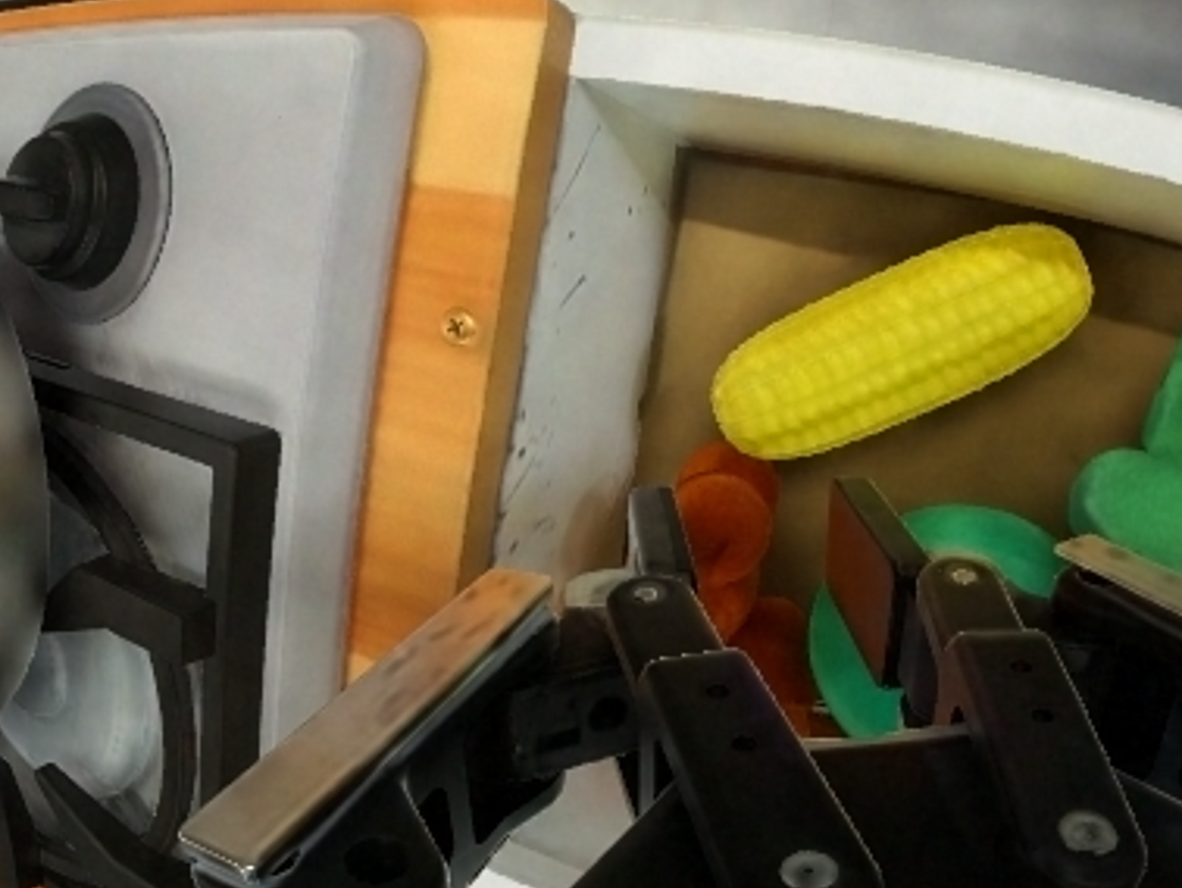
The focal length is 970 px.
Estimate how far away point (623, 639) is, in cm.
11.5
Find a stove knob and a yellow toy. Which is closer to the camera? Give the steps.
Stove knob: pixel (57, 226), depth ≈ 16.4 cm
Yellow toy: pixel (783, 392), depth ≈ 20.0 cm
Compare the depths: 16.4 < 20.0
Answer: stove knob
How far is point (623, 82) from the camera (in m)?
0.16
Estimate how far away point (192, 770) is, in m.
0.18
